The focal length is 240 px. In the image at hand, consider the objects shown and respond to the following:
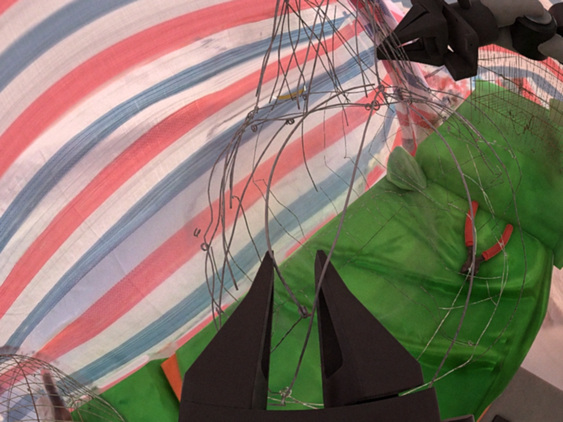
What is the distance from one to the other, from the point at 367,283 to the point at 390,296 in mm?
46

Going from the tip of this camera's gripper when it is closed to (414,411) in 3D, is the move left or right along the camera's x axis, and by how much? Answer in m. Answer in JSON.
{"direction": "right", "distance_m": 0.028}

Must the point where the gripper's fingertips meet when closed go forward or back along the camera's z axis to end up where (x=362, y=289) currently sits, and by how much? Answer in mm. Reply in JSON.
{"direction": "forward", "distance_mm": 252}

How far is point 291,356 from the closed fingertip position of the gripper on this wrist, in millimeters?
295

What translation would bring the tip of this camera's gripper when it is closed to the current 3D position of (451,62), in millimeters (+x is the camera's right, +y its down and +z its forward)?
(172, -179, 54)

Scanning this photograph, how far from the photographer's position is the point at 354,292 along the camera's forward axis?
14.82 inches

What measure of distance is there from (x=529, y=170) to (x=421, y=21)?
0.463 m

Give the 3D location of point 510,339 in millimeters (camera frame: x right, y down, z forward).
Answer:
(356, 201, 217)

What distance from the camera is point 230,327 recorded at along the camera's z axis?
0.069m

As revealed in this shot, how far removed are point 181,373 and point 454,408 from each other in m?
0.455

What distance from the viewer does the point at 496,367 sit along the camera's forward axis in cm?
20.2

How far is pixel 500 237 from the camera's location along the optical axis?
33.1cm

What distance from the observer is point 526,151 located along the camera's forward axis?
1.197 ft

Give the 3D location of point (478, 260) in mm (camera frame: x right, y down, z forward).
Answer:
(340, 86, 317)

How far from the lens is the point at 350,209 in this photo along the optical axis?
497 millimetres

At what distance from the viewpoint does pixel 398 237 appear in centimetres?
41.7

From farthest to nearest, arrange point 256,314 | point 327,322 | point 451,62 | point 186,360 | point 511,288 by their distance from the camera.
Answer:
point 186,360, point 511,288, point 451,62, point 327,322, point 256,314

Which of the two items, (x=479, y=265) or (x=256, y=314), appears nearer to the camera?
(x=256, y=314)

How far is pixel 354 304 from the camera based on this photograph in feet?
0.258

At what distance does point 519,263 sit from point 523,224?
0.275ft

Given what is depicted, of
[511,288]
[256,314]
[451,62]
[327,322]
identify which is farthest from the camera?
[511,288]

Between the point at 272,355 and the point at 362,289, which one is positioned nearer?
the point at 272,355

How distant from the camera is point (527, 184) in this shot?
1.039ft

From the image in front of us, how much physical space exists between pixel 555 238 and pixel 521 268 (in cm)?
11.0

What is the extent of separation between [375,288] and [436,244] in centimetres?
14.6

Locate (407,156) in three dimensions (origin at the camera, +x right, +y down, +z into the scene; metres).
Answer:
(0.266, -0.115, 0.456)

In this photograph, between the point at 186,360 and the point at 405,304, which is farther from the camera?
the point at 186,360
